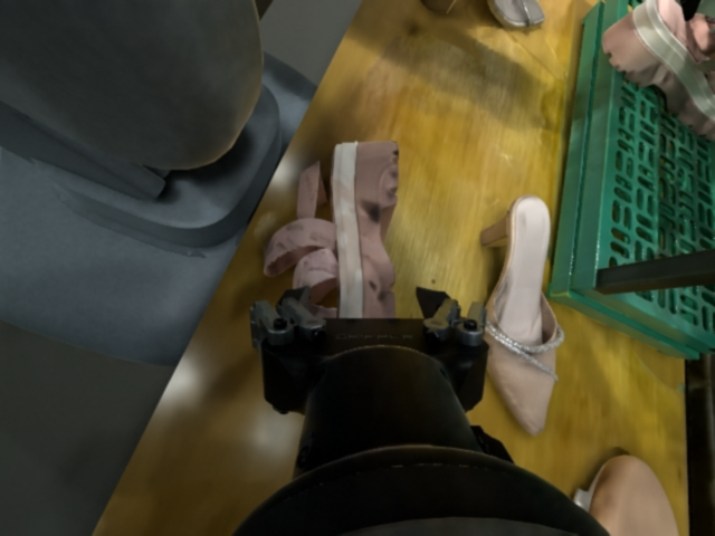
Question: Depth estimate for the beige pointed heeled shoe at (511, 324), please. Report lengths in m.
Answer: 0.350

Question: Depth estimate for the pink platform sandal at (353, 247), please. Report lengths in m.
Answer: 0.240

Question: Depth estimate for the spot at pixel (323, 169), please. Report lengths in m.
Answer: 0.342

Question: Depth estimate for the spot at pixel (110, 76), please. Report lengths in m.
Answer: 0.089

